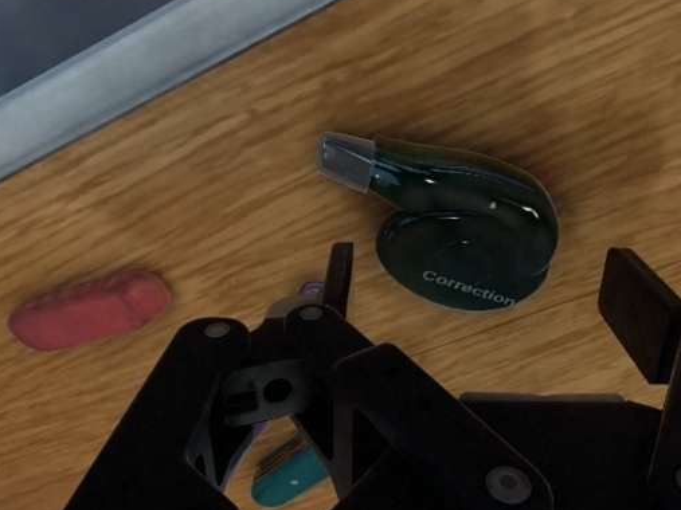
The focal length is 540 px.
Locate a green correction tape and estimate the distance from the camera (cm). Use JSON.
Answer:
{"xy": [473, 239], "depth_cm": 16.7}

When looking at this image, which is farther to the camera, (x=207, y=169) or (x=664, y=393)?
(x=664, y=393)

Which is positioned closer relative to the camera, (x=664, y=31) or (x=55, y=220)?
(x=664, y=31)

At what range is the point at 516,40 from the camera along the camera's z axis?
0.484 feet

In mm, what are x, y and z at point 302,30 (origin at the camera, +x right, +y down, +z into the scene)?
(-10, -64, 151)

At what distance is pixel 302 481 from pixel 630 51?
221mm

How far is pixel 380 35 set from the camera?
150mm

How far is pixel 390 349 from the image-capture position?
97mm

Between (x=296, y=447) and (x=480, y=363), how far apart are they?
0.306ft

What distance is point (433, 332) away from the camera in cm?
21.9

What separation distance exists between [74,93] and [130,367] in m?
0.116

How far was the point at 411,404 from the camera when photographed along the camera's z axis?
0.276 ft

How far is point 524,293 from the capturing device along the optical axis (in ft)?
0.586

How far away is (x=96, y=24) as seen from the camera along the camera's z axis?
429 millimetres

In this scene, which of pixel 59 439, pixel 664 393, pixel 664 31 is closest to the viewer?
pixel 664 31

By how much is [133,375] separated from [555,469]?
20.2cm

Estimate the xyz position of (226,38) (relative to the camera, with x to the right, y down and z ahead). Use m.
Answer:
(-0.034, -0.065, 0.163)

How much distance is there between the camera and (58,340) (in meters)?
0.218
